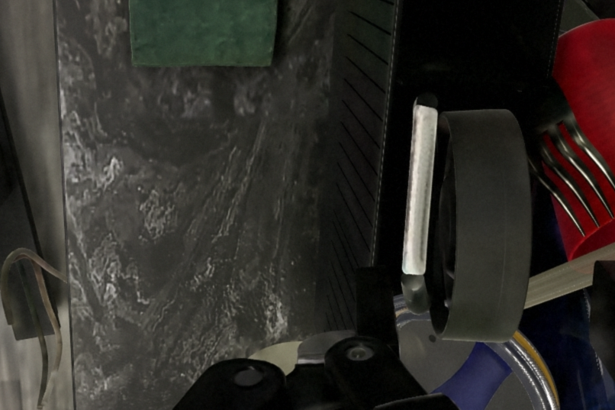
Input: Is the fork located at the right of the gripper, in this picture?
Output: yes
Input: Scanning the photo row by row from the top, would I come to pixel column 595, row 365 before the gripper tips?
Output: No.
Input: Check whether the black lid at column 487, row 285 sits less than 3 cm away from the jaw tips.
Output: no
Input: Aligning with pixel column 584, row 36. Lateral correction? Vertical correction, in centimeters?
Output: Move 6.1 cm right and 5.0 cm up.
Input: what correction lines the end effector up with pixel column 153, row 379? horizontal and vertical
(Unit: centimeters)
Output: Correction is 15.2 cm left and 16.3 cm down.
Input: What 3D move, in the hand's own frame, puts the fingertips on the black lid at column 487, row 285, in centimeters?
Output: You'd move 0.8 cm right, 1.5 cm down and 3.9 cm forward.
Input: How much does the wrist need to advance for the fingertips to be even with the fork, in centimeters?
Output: Something like 9.3 cm.
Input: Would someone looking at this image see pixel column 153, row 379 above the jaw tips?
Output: No.
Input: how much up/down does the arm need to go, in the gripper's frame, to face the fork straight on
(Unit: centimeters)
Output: 2.7 cm up in the tool frame.
